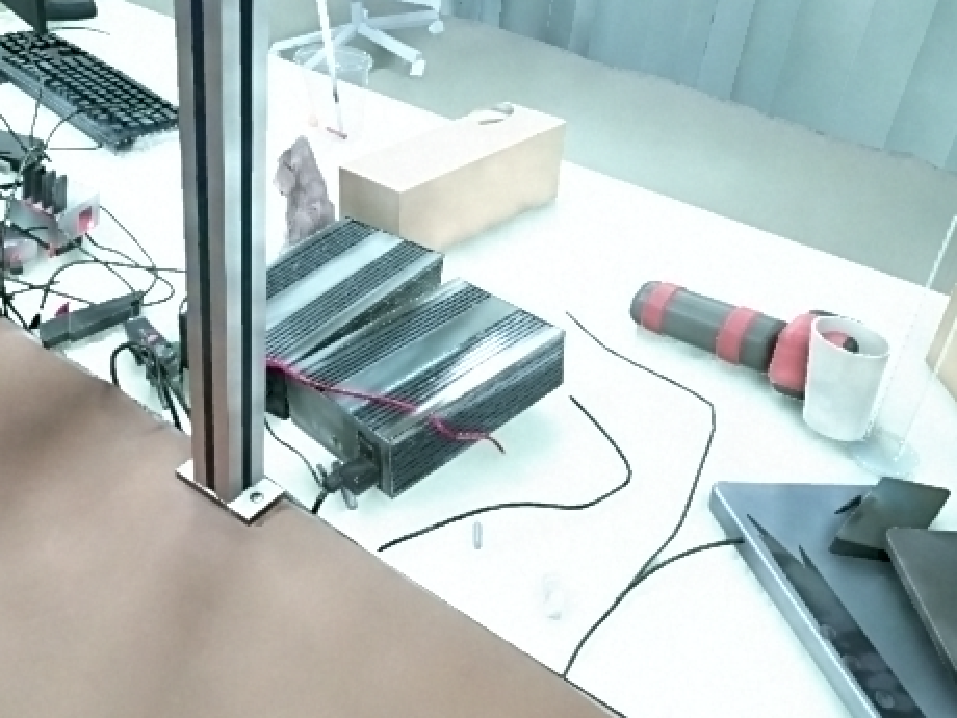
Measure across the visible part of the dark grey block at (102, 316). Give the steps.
True size ~ 10.6 cm
Opposite edges: (39, 337), (143, 303)
Size in the image = sqrt((143 - 39)**2 + (337 - 303)**2) = 109 px
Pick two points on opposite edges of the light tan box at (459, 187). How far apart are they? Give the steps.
True size ~ 12.8 cm
Opposite edges: (435, 129), (478, 233)
Size in the image = sqrt((478 - 435)**2 + (233 - 129)**2) = 113 px
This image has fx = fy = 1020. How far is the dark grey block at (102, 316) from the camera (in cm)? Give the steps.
Distance = focal length * true size / size in the image = 1020 * 10.6 / 109 = 99.2 cm
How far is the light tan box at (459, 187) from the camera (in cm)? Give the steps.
Distance = focal length * true size / size in the image = 1020 * 12.8 / 113 = 115.5 cm
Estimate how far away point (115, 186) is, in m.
1.21
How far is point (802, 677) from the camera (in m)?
0.67
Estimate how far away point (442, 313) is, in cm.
88.8
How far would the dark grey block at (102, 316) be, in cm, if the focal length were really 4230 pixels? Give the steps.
Distance = focal length * true size / size in the image = 4230 * 10.6 / 109 = 411.4 cm
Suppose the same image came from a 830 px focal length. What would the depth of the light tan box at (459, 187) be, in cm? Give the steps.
Distance = focal length * true size / size in the image = 830 * 12.8 / 113 = 94.0 cm
